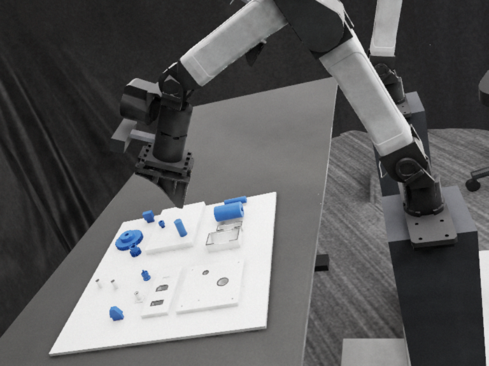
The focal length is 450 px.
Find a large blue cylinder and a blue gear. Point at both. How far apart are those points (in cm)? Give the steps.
Large blue cylinder: pixel (232, 208), depth ≈ 94.2 cm
Blue gear: pixel (131, 236), depth ≈ 98.9 cm
Difference across the image ≈ 23.2 cm
Depth difference = 98.9 - 94.2 = 4.7 cm
Straight-line distance = √(difference across the image² + depth difference²) = √(23.2² + 4.7²) = 23.7 cm
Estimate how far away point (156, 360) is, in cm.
69.4
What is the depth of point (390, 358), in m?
1.36
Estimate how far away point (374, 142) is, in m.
0.73
